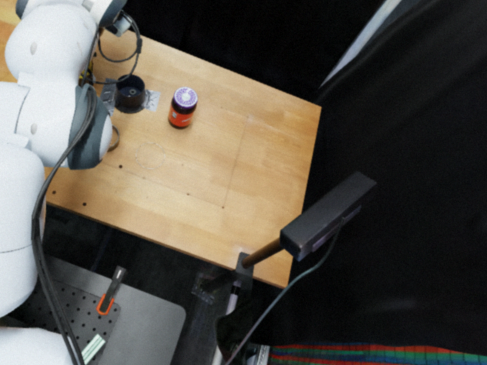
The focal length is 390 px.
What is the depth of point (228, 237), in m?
1.037
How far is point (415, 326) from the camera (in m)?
0.768
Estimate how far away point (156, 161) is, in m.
1.088
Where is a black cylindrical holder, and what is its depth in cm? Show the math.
Pixel: (137, 84)
Edges: (116, 93), (144, 95)
Size in pixels = sqrt((144 - 116)^2 + (95 - 93)^2) = 28 px
Real size ≈ 7.9 cm
Distance from the camera = focal length * real size / size in pixels = 390 * 7.9 / 28 = 110.0 cm
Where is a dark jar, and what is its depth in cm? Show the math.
Pixel: (174, 118)
Edges: (168, 111), (192, 118)
Size in pixels = sqrt((192 - 168)^2 + (118 - 111)^2) = 25 px
Real size ≈ 6.9 cm
Distance from the camera = focal length * real size / size in pixels = 390 * 6.9 / 25 = 107.6 cm
